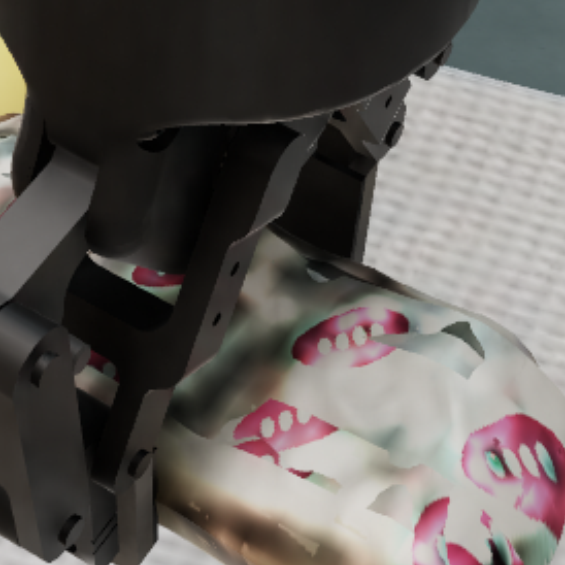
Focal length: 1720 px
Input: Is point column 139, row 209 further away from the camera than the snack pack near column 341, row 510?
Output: nope
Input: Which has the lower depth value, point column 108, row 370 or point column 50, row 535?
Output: point column 50, row 535
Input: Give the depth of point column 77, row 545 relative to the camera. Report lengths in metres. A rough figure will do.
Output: 0.30 m
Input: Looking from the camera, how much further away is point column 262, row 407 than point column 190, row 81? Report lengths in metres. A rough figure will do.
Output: 0.09 m
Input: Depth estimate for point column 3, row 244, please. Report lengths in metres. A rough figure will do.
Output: 0.23 m
